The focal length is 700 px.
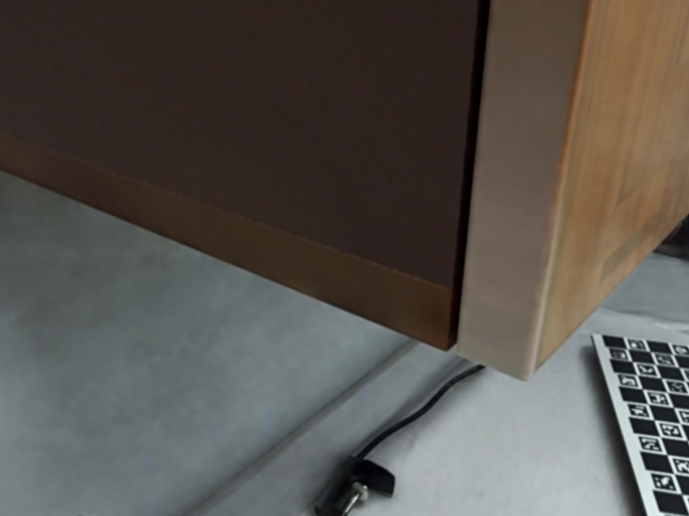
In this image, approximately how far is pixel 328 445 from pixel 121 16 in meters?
0.64

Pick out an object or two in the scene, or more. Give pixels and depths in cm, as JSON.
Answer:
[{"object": "black clamp", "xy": [366, 481], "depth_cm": 78.1}]

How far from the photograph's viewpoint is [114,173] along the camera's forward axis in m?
0.24

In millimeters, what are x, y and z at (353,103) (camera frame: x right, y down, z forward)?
(2, -35, 166)

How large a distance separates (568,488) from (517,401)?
0.16m

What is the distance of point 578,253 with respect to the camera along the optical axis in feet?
0.54

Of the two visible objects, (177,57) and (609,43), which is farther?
(177,57)

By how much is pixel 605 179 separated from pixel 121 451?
47.7 centimetres

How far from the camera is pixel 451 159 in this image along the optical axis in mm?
155

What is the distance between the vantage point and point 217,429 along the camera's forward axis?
2.070 ft

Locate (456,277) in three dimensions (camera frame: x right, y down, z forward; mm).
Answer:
(26, 5, 167)

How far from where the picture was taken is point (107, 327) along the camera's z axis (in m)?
0.50

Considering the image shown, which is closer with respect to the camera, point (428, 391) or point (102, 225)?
point (102, 225)

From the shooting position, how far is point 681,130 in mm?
204

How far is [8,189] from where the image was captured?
1.341ft

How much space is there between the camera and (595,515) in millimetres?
766

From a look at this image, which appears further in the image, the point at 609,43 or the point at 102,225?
the point at 102,225

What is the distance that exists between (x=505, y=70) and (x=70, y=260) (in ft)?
1.26
